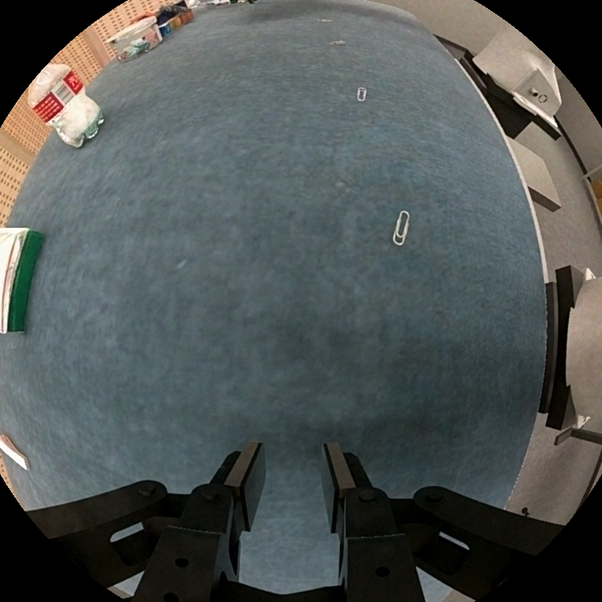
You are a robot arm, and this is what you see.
[INFO] distance between the cola bottle at [92, 129] and point [262, 483]: 0.373 meters
[INFO] point [397, 226] depth: 0.149 meters
[INFO] point [338, 491] depth: 0.055 meters
[INFO] depth of the cola bottle at [92, 129]: 0.153 meters
[INFO] point [241, 531]-point [262, 483] closer to camera: point [241, 531]
[INFO] point [241, 531] → point [397, 226] length: 0.180 meters
